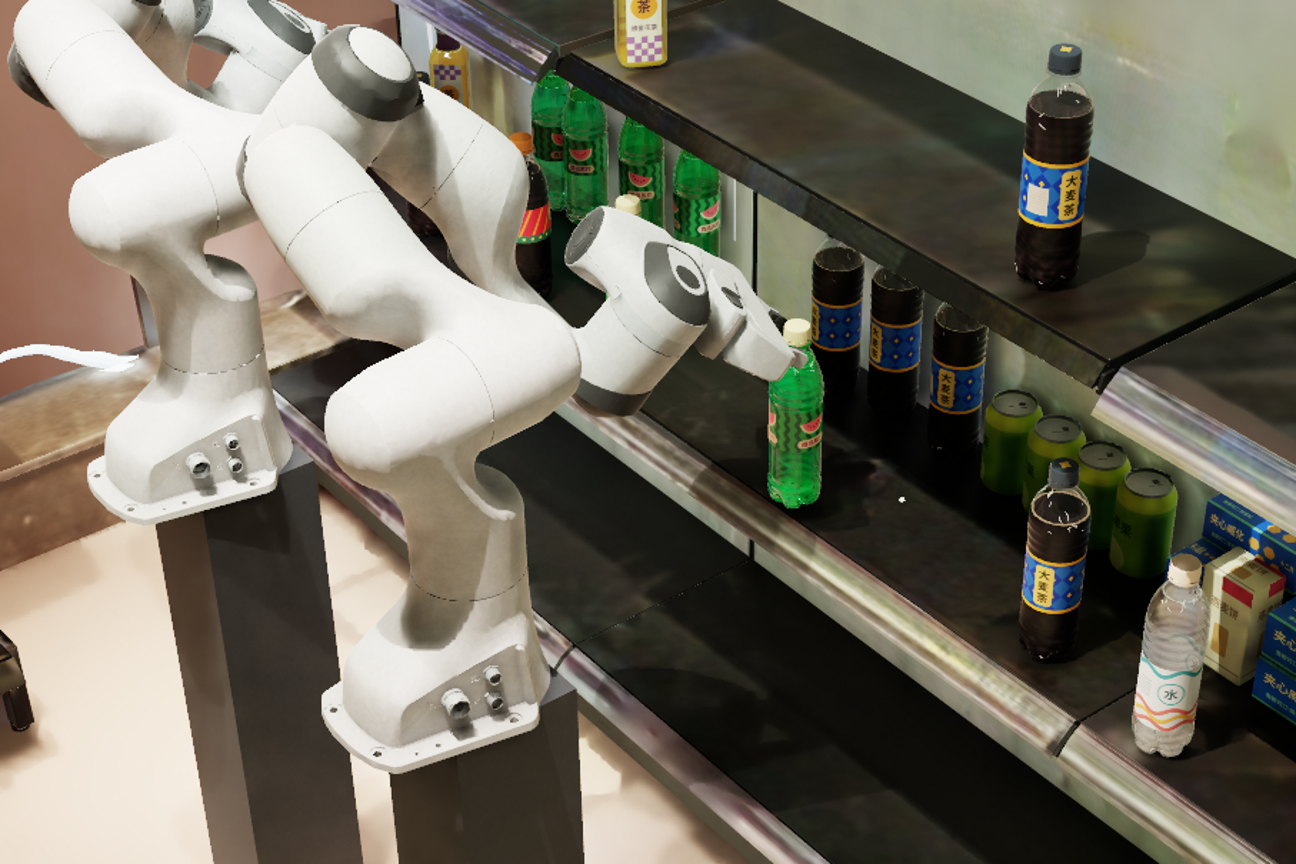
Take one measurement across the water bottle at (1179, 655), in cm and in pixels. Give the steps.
Physical size ≈ 6.1 cm
Endpoints: (1141, 650), (1204, 659)
Apparent size = √((1204 − 1141)² + (659 − 650)²) = 64 px
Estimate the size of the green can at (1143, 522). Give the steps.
Physical size ≈ 12.3 cm
Endpoints: (1136, 578), (1150, 468)
Apparent size = √((1150 − 1136)² + (578 − 468)²) = 111 px
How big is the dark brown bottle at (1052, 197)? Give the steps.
Physical size ≈ 24.1 cm
Endpoints: (1044, 288), (1066, 42)
Apparent size = √((1066 − 1044)² + (288 − 42)²) = 247 px
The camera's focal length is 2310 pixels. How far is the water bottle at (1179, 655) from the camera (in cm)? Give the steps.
Distance = focal length × physical size / apparent size = 2310 × 6.1 / 64 = 220.2 cm
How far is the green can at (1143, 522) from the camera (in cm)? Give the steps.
Distance = focal length × physical size / apparent size = 2310 × 12.3 / 111 = 256.0 cm
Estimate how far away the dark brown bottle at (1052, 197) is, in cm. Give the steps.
Distance = focal length × physical size / apparent size = 2310 × 24.1 / 247 = 225.4 cm
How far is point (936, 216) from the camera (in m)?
2.353
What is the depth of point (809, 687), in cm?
308.3
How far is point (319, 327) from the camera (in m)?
3.840
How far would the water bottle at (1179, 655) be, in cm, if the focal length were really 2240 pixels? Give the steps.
Distance = focal length × physical size / apparent size = 2240 × 6.1 / 64 = 213.5 cm
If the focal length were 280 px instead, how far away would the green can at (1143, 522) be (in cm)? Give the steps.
Distance = focal length × physical size / apparent size = 280 × 12.3 / 111 = 31.0 cm
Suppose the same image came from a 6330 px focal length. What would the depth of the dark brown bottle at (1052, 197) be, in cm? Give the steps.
Distance = focal length × physical size / apparent size = 6330 × 24.1 / 247 = 617.6 cm
